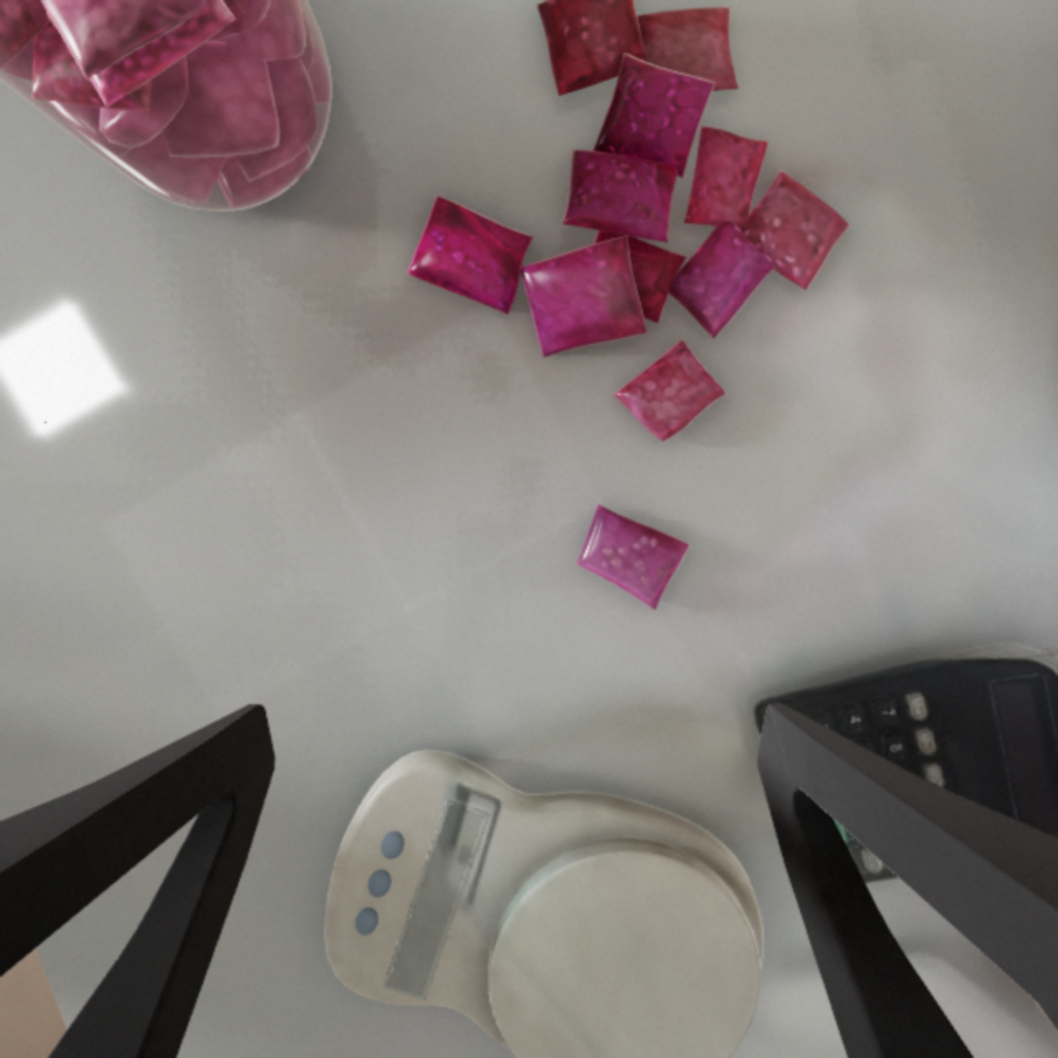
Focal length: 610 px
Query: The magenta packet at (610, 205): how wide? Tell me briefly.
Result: Around 5.1 centimeters, I'd say.
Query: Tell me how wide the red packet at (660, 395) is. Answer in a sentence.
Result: It's about 4.3 centimeters across.
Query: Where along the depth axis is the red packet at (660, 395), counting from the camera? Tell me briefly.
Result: Looks like 31.4 centimeters.
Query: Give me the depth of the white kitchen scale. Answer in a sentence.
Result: It's roughly 30.9 centimeters from the lens.
